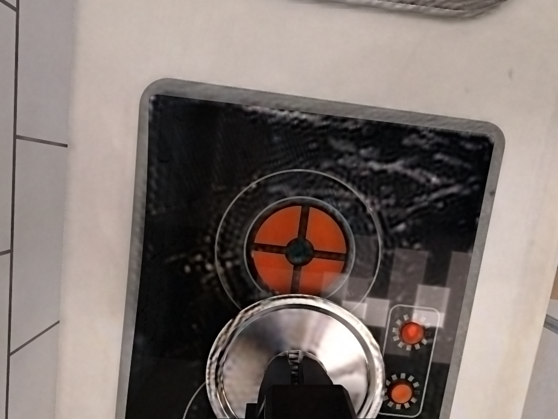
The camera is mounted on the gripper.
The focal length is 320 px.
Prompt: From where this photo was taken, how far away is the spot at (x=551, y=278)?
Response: 7.3 in

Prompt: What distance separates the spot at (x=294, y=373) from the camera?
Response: 6.6 in

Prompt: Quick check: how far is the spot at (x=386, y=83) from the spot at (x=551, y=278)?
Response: 5.8 in

